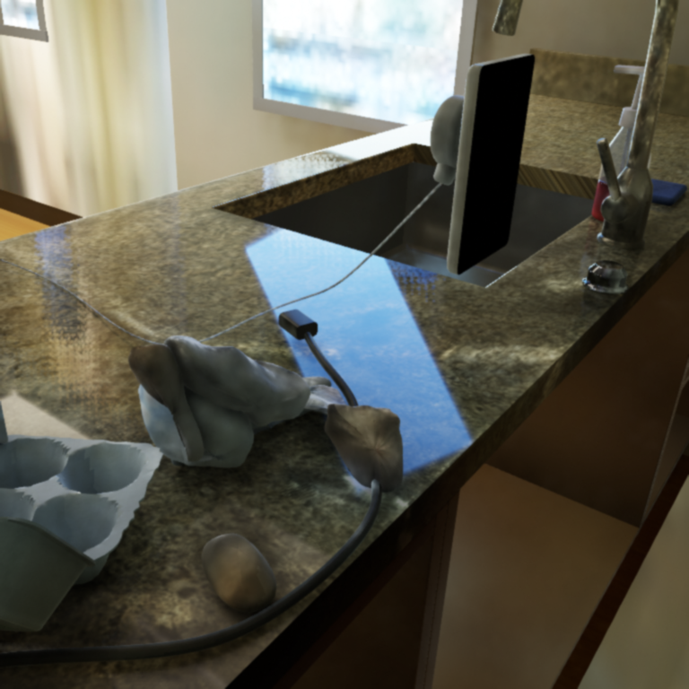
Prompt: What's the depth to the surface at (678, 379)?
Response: 142.3 centimetres

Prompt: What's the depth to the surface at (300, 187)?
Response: 114.0 centimetres

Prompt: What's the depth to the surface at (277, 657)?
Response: 39.4 centimetres

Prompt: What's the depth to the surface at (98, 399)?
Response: 57.6 centimetres

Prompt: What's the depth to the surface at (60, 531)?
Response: 42.7 centimetres

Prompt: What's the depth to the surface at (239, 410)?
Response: 47.3 centimetres

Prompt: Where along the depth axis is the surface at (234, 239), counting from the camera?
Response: 89.8 centimetres

